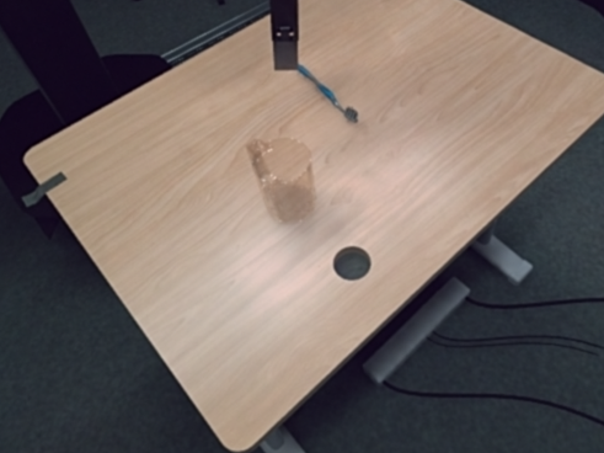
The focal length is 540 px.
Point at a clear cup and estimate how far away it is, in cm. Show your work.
Location: (282, 164)
Endpoints: (274, 139), (301, 221)
Size in the image = √((301 − 274)² + (221 − 139)²) = 86 px
Physical size ≈ 12.0 cm
Depth = focal length × physical size ÷ size in the image = 540 × 12.0 ÷ 86 = 75.3 cm
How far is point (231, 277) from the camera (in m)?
0.698
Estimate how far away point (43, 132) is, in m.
1.406
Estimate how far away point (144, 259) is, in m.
0.722
